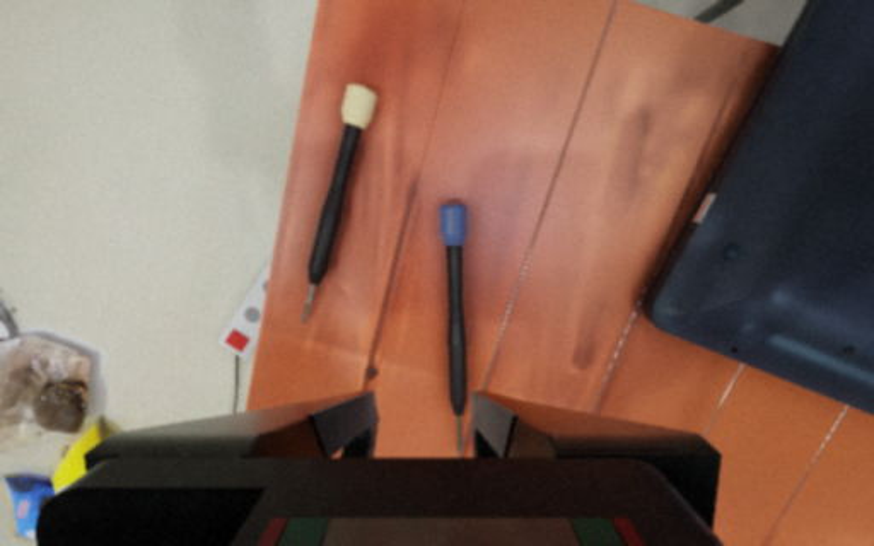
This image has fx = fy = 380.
I need to move sideways to line up with the small black handled screwdriver at [454, 241], and the move is 1.2 centimetres to the right.
Along the tool axis, the dark flat rectangular panel at [745, 125] sits beyond the tool tip by 4.6 centimetres.
In the plane normal to the approach direction, the tool must move to align with the point at [791, 132] by 14.1 centimetres to the right and 9.5 centimetres up.
Of the point at [767, 106] and the point at [646, 297], the fingers are closer to the point at [646, 297].
The small black handled screwdriver at [454, 241] appears at a camera distance of 16.6 centimetres.
